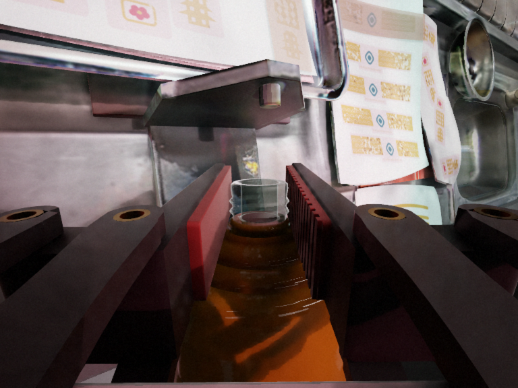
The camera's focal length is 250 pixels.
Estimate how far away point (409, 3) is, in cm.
40.3
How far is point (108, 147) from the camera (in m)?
0.21
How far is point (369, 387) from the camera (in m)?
0.02
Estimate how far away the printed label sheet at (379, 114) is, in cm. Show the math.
True span: about 22.2 cm
Endpoints: (375, 35), (383, 180)
Apparent span = sqrt((383 - 375)^2 + (180 - 35)^2) = 145 px
Depth = focal length * true span / apparent span = 250 * 22.2 / 145 = 38.3 cm
